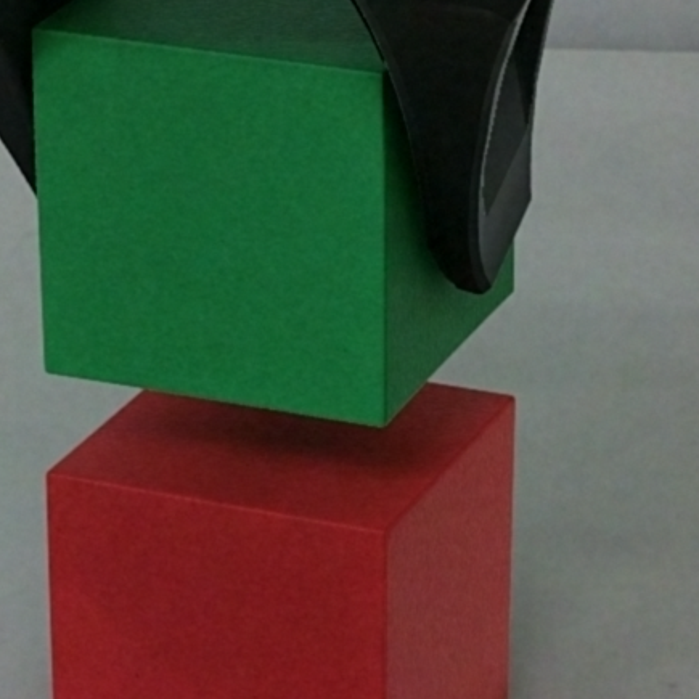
The camera is separated from the point at (460, 410) by 0.608 m.
The red cube @ (301, 637) and the point at (265, 217) sit about 0.060 m from each other.
Relative to the camera, the red cube @ (301, 637) sits at a depth of 0.582 m.
From the viewpoint of this photo, the point at (265, 217) is 0.562 m away.
In camera coordinates, the point at (159, 240) has a depth of 0.569 m.
The distance between the camera and the point at (282, 646) comes out to 0.584 m.
The scene depth at the point at (658, 384) is 0.744 m.
From the viewpoint of this photo, the point at (363, 163) is 0.553 m away.
